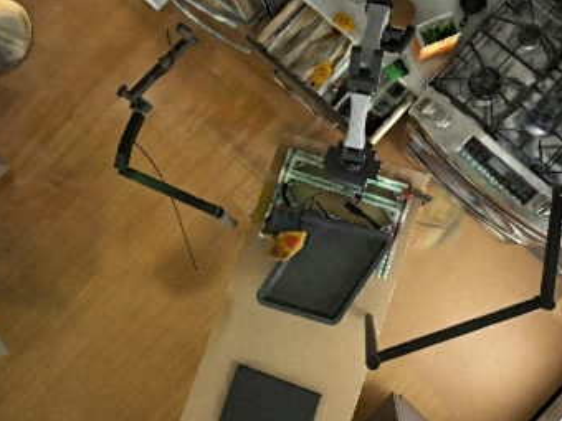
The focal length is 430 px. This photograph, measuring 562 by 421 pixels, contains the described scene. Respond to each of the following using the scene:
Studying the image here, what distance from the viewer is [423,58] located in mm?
1478

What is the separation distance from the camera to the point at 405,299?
2.30 meters

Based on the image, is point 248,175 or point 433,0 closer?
point 433,0

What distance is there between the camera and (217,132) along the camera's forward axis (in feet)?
8.44

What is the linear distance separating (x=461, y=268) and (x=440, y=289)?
0.17 meters

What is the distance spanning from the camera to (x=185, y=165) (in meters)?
2.60

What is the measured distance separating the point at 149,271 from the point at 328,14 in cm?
176.6

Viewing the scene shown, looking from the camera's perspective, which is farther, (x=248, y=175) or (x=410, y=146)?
(x=248, y=175)

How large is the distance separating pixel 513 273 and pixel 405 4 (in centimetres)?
153.3

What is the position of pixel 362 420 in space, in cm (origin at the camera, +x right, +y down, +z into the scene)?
(44.6, 113.2, 230.9)

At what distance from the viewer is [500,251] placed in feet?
7.28

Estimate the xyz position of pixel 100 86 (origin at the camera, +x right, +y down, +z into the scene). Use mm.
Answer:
(-1102, -765, 2738)

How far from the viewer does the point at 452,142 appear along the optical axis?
56.98 inches

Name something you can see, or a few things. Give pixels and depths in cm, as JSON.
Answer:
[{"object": "dark flat slab", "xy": [276, 400], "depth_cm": 163.0}]

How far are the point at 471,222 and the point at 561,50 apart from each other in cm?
105.6

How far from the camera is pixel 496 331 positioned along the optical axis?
86.61 inches

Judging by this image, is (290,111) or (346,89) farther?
(290,111)

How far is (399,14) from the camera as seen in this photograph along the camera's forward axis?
1.48 metres
